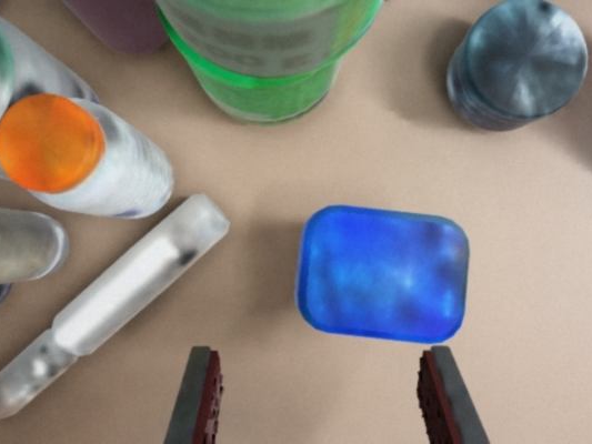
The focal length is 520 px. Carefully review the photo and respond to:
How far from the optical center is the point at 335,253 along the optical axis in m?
0.197

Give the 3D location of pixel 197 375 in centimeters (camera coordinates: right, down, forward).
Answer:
(-2.6, 4.0, 13.7)

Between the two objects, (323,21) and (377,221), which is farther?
(377,221)

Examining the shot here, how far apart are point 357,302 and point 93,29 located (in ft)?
0.613

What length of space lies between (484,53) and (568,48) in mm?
39

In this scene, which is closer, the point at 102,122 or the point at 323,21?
the point at 323,21

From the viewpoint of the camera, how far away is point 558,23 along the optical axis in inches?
9.78

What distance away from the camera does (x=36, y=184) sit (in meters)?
0.179

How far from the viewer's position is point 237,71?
0.196m

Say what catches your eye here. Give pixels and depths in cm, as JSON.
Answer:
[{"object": "small dark jar", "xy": [472, 111], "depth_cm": 26.7}, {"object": "translucent tube", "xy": [88, 308], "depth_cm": 25.9}, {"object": "white bottle", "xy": [131, 177], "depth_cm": 21.2}, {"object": "beige small bottle", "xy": [21, 251], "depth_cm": 23.4}]

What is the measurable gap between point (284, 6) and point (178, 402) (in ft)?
0.348

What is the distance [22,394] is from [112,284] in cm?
7.3

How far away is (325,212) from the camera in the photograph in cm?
19.9

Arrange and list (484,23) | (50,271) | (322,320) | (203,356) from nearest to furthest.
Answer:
(203,356), (322,320), (484,23), (50,271)

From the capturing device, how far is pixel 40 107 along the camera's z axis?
0.180 meters

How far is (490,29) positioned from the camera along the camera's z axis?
248 mm

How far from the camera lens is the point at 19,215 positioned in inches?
9.63

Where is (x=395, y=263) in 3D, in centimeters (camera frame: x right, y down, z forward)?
(3.8, 1.6, 19.8)
